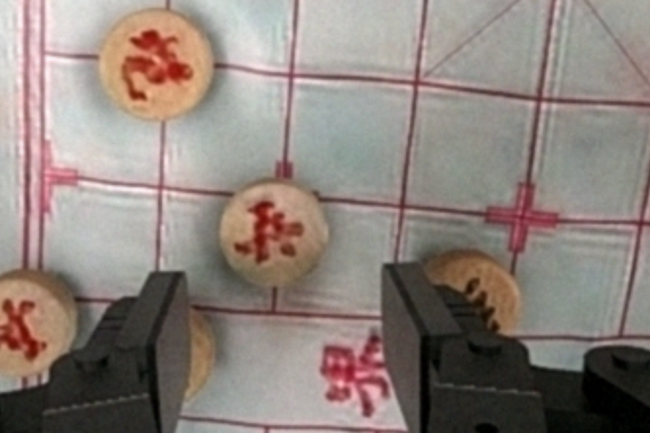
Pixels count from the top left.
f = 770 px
Would a 0.01 metres slot accommodate the wooden chess piece red soldier seen at (276,236) widthwise? Answer: No
What is the depth value of the wooden chess piece red soldier seen at (276,236) (meters)? No need to be exact. Answer: 0.17 metres
